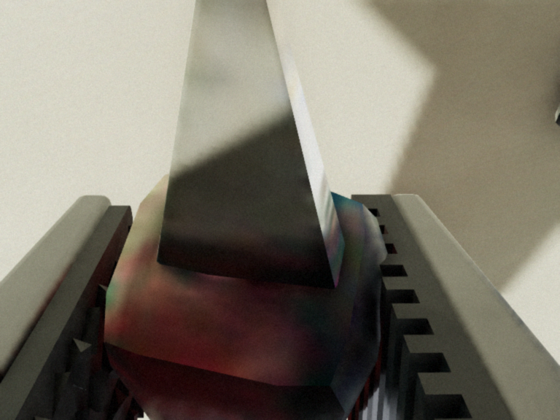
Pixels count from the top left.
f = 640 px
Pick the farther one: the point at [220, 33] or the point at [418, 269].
the point at [418, 269]

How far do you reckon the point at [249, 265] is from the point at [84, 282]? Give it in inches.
about 0.6 inches

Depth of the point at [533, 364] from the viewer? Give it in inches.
about 1.5 inches

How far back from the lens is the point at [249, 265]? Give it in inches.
about 1.7 inches

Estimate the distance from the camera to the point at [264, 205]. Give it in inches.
about 1.5 inches

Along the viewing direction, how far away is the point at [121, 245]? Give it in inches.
about 2.4 inches

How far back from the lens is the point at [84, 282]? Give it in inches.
about 1.9 inches

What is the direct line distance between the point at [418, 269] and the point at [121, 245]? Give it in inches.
about 1.1 inches

